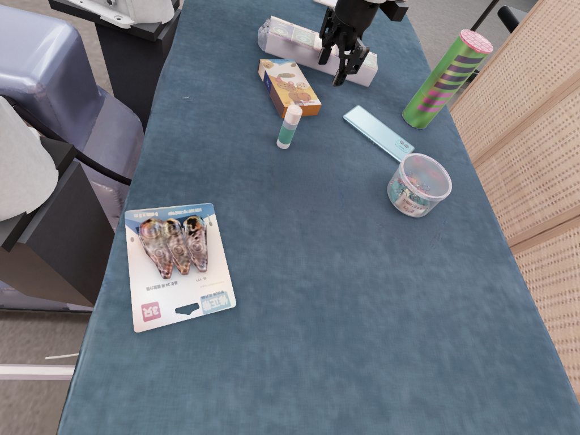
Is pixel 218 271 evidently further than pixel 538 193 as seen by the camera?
No

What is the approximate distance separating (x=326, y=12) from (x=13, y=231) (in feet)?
2.13

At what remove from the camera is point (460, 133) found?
1.59 m

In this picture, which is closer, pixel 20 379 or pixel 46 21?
pixel 46 21

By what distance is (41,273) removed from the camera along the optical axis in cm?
48.2

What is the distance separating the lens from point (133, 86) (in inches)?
29.80

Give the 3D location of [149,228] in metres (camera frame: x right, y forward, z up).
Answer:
(-0.194, 0.411, -0.015)

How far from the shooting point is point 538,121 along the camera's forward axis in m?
1.15

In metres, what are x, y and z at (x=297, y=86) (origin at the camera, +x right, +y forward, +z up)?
(0.016, 0.640, 0.280)

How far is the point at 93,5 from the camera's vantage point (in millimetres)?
608

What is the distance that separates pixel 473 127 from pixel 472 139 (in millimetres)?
67

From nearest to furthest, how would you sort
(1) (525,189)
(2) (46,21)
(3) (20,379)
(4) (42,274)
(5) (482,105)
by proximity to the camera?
1. (4) (42,274)
2. (2) (46,21)
3. (3) (20,379)
4. (1) (525,189)
5. (5) (482,105)

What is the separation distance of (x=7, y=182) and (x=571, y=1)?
5.840 feet

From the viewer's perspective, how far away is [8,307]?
0.79m

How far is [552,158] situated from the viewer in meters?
1.03

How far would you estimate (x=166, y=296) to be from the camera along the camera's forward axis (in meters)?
0.39

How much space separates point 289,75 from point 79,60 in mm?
413
